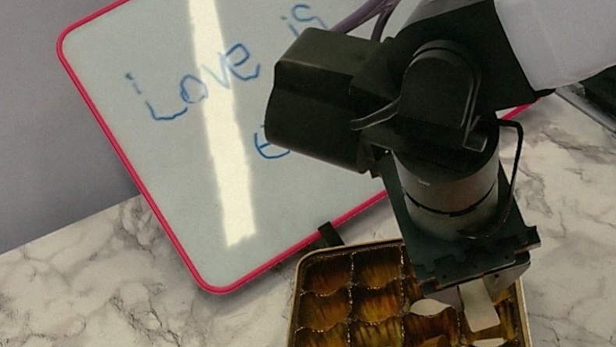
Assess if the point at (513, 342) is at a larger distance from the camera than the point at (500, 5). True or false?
true
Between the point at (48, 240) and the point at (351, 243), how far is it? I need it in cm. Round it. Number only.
38
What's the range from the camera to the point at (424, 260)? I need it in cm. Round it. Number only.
59
